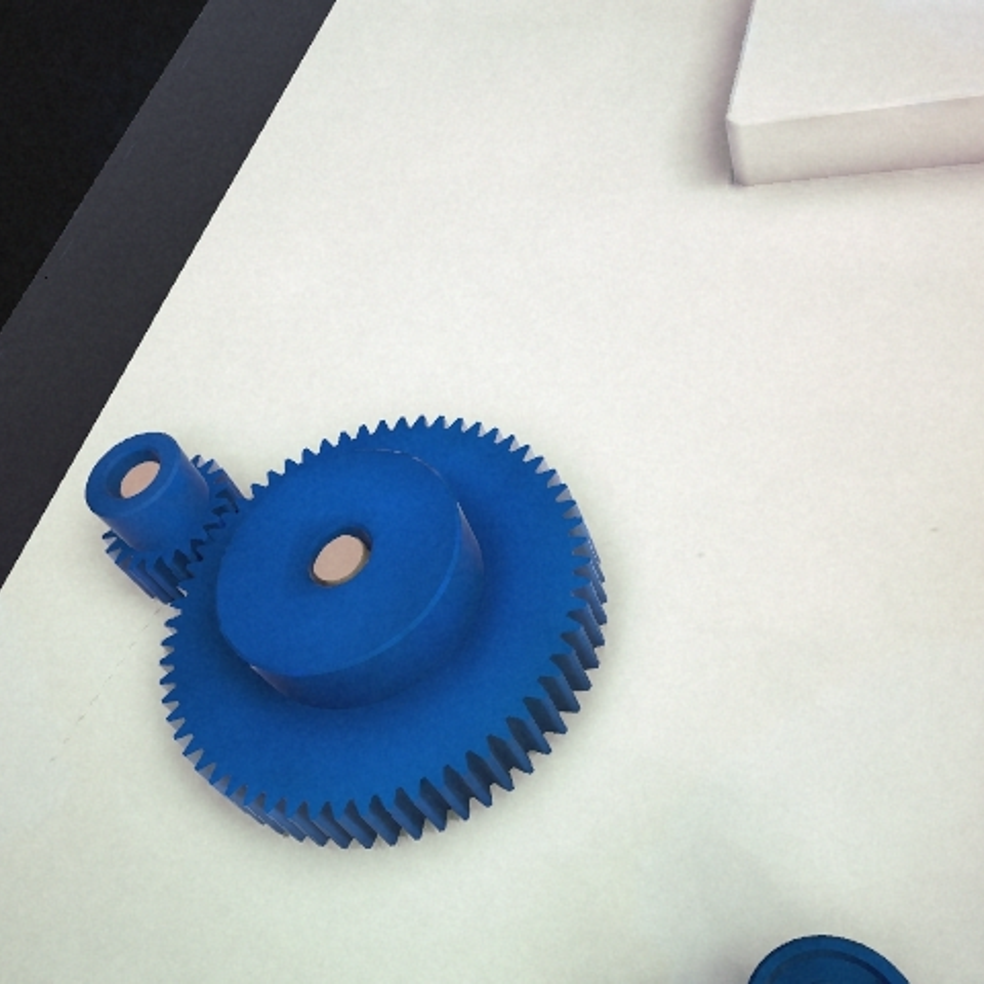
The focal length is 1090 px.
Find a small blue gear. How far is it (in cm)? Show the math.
Pixel: (150, 521)
Edges: (92, 469), (207, 545)
Apparent span = √((207 - 92)² + (545 - 469)²) = 138 px
Real span ≈ 2.1 cm
Depth = focal length · real span / apparent span = 1090 · 2.1 / 138 = 16.6 cm
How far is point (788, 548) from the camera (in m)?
0.138
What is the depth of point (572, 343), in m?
0.174
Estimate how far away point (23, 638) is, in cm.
17.8
